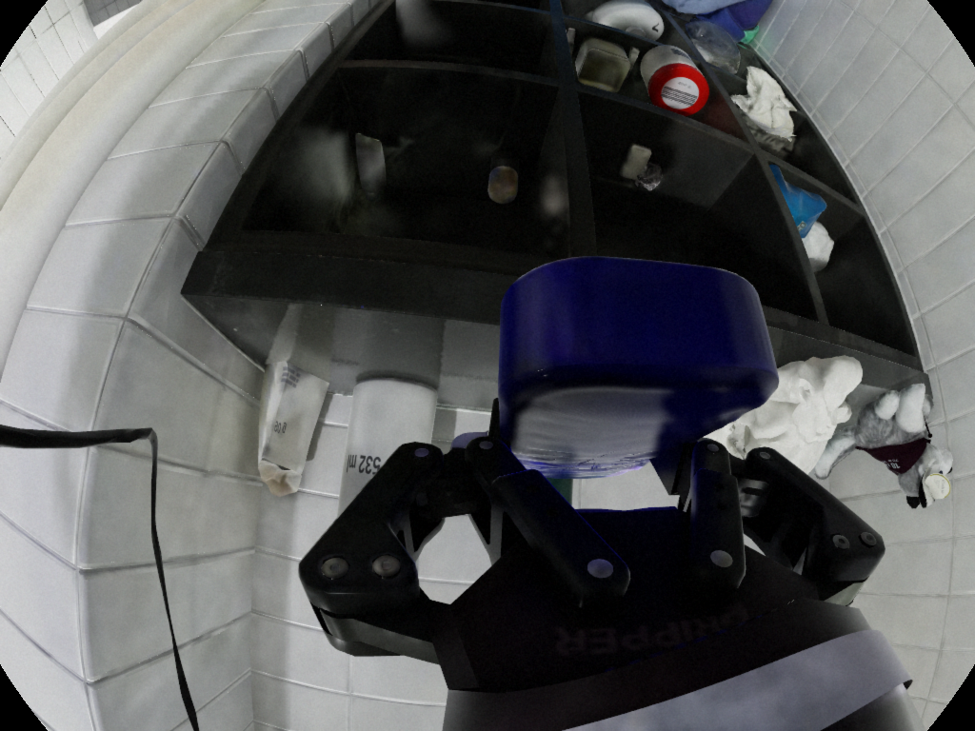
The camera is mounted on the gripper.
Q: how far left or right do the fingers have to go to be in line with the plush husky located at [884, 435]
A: 15.2 inches to the right
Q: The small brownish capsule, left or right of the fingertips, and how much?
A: 1.6 inches to the left
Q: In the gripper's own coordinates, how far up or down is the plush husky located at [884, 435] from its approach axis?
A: 3.4 inches down
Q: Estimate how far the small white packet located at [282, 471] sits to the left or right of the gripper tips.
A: 9.6 inches to the left
